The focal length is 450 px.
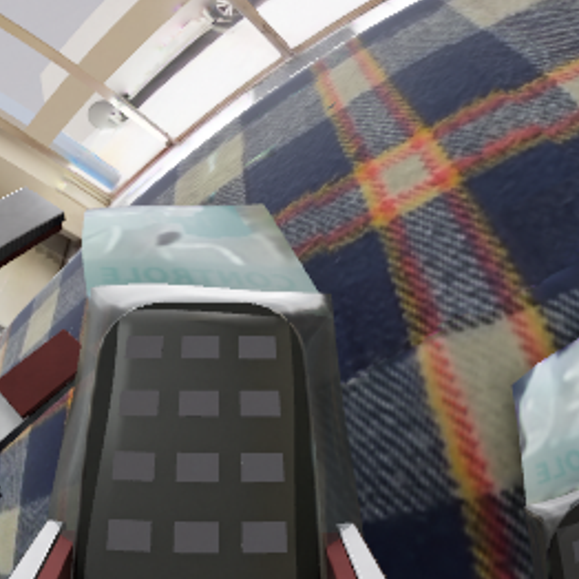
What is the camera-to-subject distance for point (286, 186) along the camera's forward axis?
257 mm

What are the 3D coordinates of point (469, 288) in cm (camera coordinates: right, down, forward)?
(6.6, -0.3, 15.7)

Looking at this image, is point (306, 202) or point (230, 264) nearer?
point (230, 264)

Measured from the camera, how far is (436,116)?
0.699 feet

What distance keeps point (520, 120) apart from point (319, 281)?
0.401ft

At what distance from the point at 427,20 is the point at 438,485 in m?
0.284

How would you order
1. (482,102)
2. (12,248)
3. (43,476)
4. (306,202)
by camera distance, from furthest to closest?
(43,476), (306,202), (482,102), (12,248)

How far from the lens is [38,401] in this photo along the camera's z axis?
157 millimetres

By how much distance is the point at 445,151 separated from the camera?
0.198 metres

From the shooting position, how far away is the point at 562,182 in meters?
0.153

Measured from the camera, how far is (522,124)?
178mm

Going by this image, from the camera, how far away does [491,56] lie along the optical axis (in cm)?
21.1

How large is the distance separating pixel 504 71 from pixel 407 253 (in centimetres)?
12.0

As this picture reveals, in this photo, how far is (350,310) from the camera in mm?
184

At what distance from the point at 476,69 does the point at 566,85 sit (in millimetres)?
53

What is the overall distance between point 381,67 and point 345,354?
195mm

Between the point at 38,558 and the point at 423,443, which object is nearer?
the point at 38,558

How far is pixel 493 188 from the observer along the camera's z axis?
0.563ft

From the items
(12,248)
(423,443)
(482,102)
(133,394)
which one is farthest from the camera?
(482,102)

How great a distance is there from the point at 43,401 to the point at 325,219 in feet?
0.508

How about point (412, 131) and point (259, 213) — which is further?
point (412, 131)

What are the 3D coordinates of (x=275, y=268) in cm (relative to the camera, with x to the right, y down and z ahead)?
(-0.4, -0.5, 11.5)

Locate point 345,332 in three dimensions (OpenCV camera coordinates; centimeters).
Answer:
(2.3, 1.7, 18.0)
